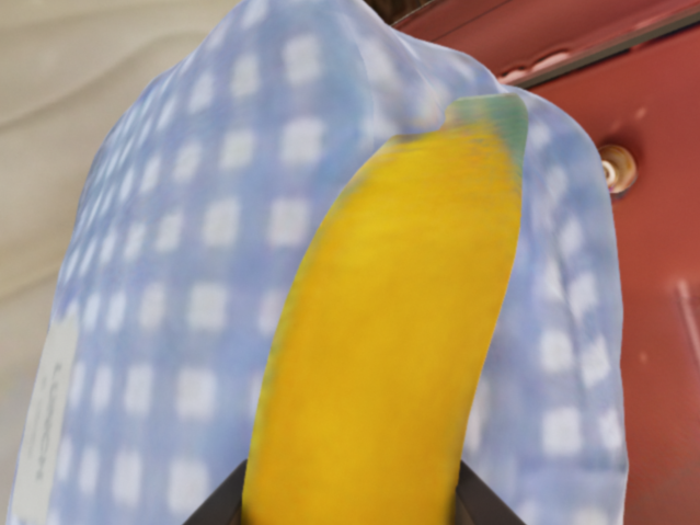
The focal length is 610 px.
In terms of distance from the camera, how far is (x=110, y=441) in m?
0.149

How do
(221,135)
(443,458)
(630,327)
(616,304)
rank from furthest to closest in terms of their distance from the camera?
(630,327) > (616,304) > (221,135) > (443,458)

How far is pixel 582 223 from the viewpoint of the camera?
18.4 cm

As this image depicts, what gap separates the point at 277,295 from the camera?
133 millimetres

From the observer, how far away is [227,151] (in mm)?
153

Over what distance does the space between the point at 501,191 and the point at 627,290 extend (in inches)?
13.28

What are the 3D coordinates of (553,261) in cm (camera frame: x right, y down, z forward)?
(5.8, 0.0, 17.0)

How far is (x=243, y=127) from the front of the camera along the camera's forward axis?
0.152 metres

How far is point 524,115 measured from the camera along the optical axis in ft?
0.444

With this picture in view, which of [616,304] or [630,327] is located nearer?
[616,304]

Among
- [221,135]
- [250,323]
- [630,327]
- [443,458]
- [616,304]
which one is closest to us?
[443,458]

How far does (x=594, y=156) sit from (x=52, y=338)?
0.185 m

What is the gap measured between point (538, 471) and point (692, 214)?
266 millimetres

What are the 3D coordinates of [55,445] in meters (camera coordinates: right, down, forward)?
(-0.083, 0.052, 0.176)

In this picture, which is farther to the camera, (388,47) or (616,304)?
(616,304)

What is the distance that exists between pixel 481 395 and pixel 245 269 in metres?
0.064

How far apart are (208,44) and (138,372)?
0.094m

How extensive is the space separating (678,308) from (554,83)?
0.541 ft

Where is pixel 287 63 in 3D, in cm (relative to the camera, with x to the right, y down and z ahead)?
(-1.5, -4.8, 14.5)

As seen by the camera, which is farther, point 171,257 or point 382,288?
point 171,257

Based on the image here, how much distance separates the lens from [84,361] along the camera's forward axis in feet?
0.567

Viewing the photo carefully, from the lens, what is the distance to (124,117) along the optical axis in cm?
25.2

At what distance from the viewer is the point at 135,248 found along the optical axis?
0.168 m
